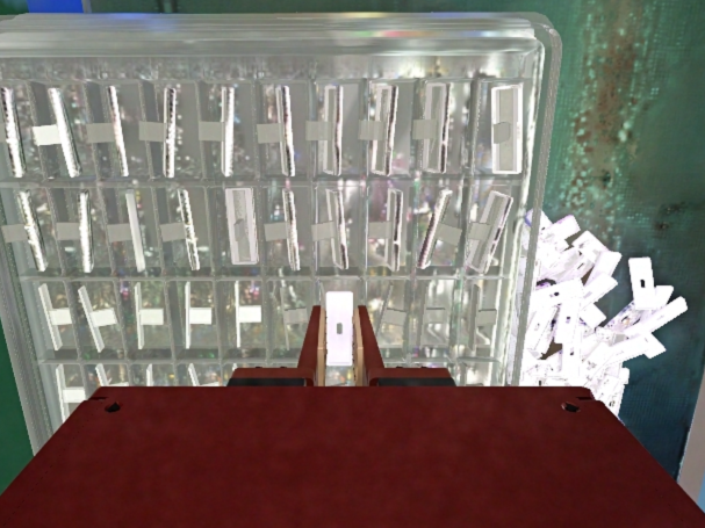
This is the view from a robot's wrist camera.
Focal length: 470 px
How much space is there between your fingertips and the white strip located at (x=631, y=348)?
Options: 109 mm | 453 mm | 54 mm | 223 mm
Answer: 223 mm
